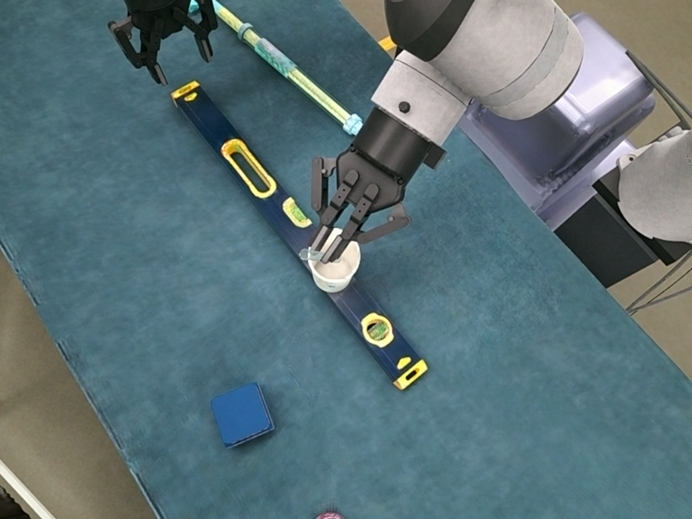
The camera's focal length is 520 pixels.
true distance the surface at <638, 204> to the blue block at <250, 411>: 644 millimeters
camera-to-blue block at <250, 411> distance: 644 millimeters
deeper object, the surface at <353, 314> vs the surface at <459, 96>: the surface at <353, 314>
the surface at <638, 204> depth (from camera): 790 millimeters
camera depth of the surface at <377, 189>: 542 millimeters
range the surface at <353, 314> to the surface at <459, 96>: 340 millimeters
